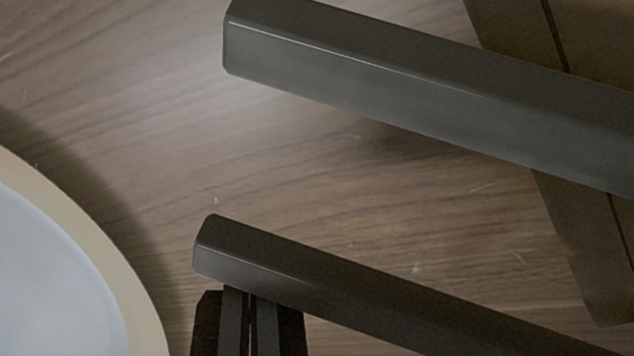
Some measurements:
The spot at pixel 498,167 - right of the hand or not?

yes

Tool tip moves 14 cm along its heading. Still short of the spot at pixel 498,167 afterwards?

no

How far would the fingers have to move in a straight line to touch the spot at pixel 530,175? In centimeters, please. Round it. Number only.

12

